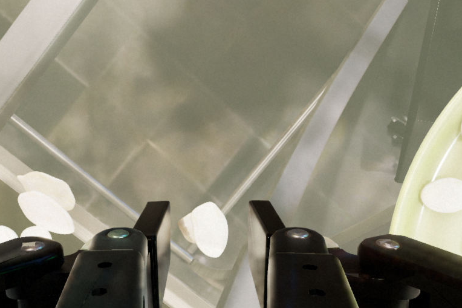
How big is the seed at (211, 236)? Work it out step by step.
Physical span ~ 1.9 cm
Edges: (205, 202), (215, 257)
Apparent span = sqrt((215 - 205)**2 + (257 - 202)**2) = 56 px
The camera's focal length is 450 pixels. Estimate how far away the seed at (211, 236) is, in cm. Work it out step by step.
Distance = focal length * physical span / apparent span = 450 * 1.9 / 56 = 15.3 cm
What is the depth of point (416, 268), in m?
0.086
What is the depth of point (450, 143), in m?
0.152
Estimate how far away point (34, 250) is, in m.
0.095
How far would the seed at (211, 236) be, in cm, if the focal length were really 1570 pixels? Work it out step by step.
Distance = focal length * physical span / apparent span = 1570 * 1.9 / 56 = 53.3 cm
